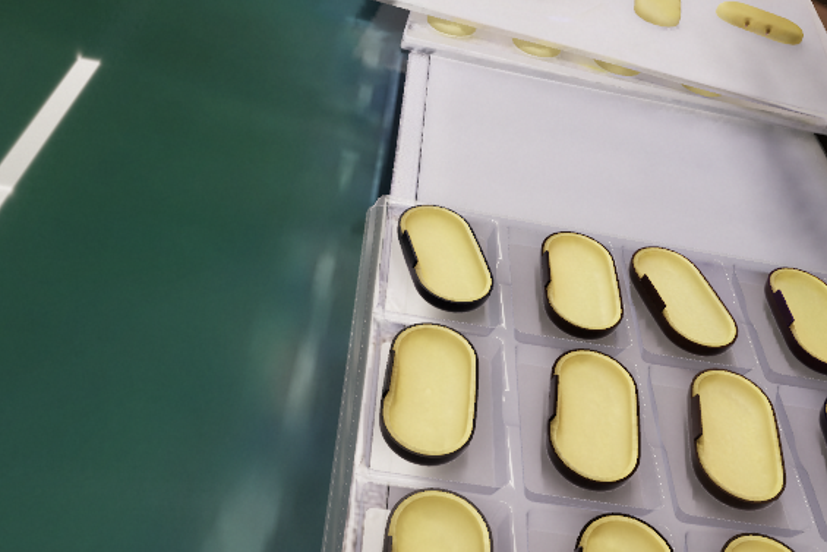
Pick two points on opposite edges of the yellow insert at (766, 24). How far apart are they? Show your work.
Actual span ~ 8.1 cm
Opposite edges: (717, 6), (802, 37)
Span in pixels = sqrt((802 - 717)**2 + (37 - 6)**2) = 90 px
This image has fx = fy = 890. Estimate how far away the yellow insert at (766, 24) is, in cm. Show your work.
Depth = focal length * actual span / span in pixels = 890 * 8.1 / 90 = 80.1 cm
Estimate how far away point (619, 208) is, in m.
0.60
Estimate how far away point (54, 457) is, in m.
0.38
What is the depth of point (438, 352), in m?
0.46
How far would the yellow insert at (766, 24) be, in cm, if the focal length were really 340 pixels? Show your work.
Depth = focal length * actual span / span in pixels = 340 * 8.1 / 90 = 30.6 cm
